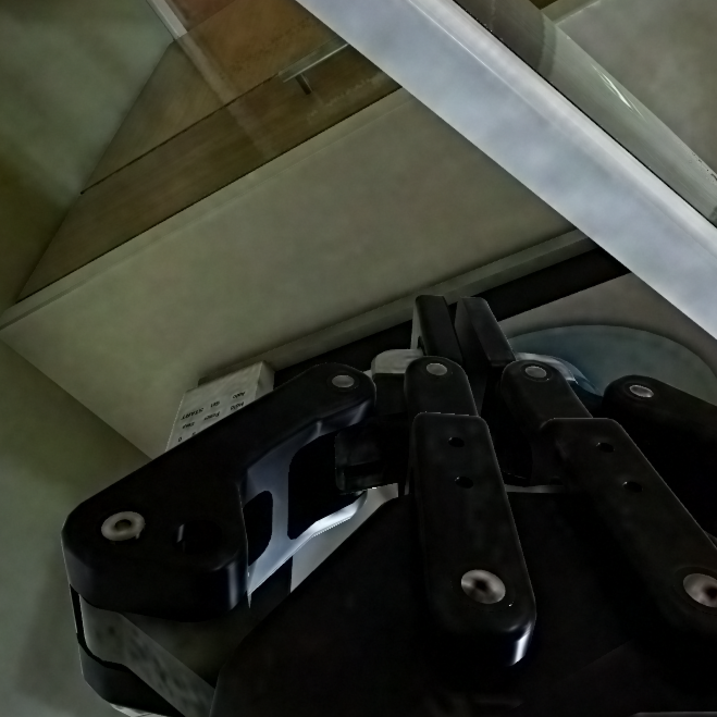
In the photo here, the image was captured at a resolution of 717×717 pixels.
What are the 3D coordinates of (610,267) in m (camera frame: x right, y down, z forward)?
(0.205, -0.075, 0.536)

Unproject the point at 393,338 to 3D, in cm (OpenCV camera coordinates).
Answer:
(3.2, -1.9, 60.3)

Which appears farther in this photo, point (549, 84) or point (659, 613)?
point (549, 84)

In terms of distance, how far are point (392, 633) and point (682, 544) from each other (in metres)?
0.037

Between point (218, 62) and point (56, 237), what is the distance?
352 millimetres

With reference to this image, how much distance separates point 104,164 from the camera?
0.848 m

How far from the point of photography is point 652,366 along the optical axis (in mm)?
594

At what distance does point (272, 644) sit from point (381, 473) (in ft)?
0.181

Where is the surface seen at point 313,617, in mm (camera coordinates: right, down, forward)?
(-5, 29, 80)

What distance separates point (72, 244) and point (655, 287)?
24.57 inches

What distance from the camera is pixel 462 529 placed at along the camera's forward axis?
0.084 m

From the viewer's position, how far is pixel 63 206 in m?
0.795

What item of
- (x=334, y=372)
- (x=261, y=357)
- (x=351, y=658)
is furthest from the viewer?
(x=261, y=357)

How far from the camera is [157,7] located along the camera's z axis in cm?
122.6

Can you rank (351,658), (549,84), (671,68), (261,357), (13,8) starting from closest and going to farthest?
1. (351,658)
2. (549,84)
3. (671,68)
4. (261,357)
5. (13,8)

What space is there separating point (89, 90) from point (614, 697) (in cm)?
104.6

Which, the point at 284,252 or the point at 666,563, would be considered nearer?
the point at 666,563

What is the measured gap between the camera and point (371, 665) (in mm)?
75

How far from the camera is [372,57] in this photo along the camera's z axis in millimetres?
168

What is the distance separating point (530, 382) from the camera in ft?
0.413

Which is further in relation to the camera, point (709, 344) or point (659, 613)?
point (709, 344)

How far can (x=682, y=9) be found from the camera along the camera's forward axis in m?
0.440

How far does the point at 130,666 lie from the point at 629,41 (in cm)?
50.4
